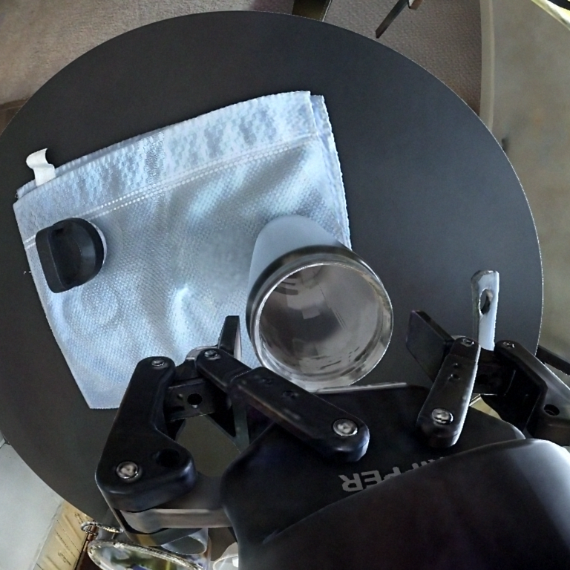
| lateral and vertical gripper move to the black lid at x=67, y=255 (cm; use signs: + is right and down) | (-25, -1) |
| EE vertical move in image to aim at point x=309, y=332 | down |
| left or right from the fingertips to the gray frying pan at x=489, y=311 | right |
| point x=427, y=231 from fingertips, gripper axes (cm; use signs: + is right and down and forward) | (17, -2, 21) |
| lateral correction for point x=464, y=257 (cm; use signs: + is right) | 23 |
| the black lid at x=67, y=255 distance from lens (cm) | 29 |
| the gray frying pan at x=489, y=311 approach depth from fingertips (cm) | 11 |
